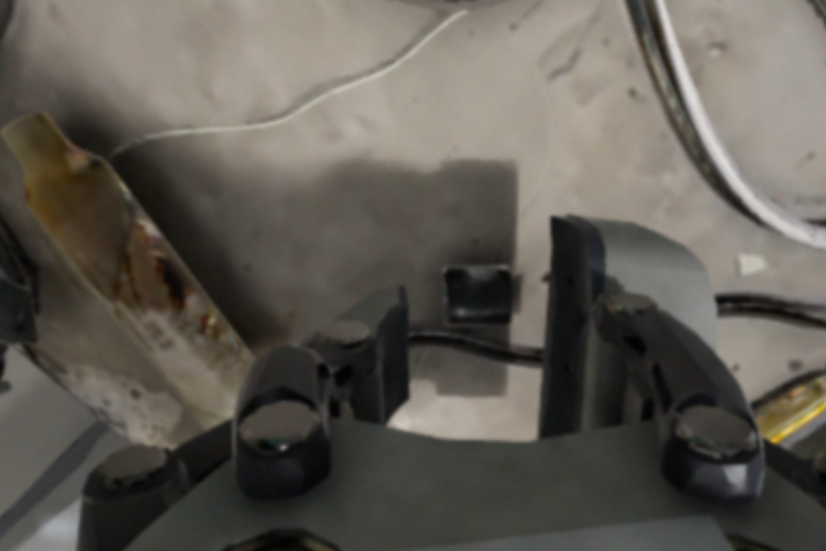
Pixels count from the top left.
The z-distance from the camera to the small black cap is 5.9 in.
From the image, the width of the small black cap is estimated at 0.6 in.
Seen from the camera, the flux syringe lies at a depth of 5.6 in.
